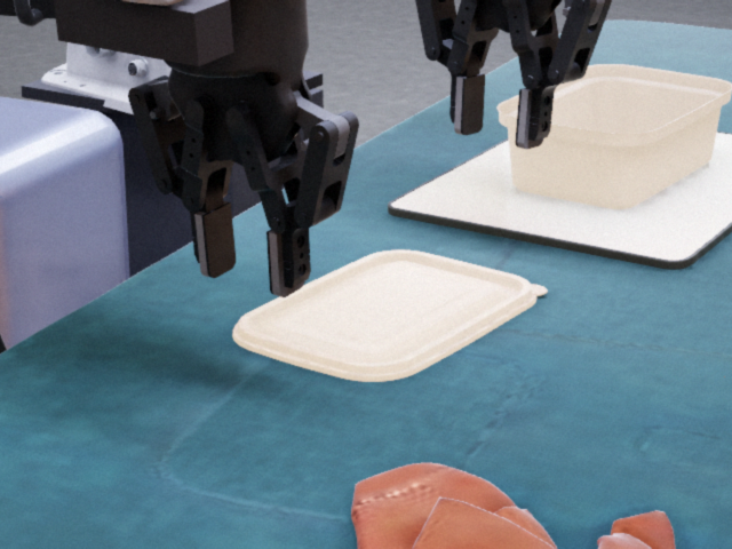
Q: Please tell me the depth of the white board near column 681, row 241 as seen from the camera.
A: That's 45.7 in.
Q: Work out how much farther point column 461, row 199 lies from the camera than point column 459, row 296 does.
A: Roughly 7.0 in.
Q: Find the depth of point column 137, row 121.
A: 36.8 in, roughly.
Q: When you look at this picture and think about how far things are from the camera, which would you say is nearer, point column 233, row 70 or point column 316, row 331?
A: Point column 233, row 70 is nearer the lens.
Q: Check which of point column 159, row 140 and point column 651, row 190 is farther from the camera.
A: The farther one is point column 651, row 190.
Q: Any idea how far the white board near column 681, row 241 is from point column 316, row 331?
A: Just about 11.0 in.
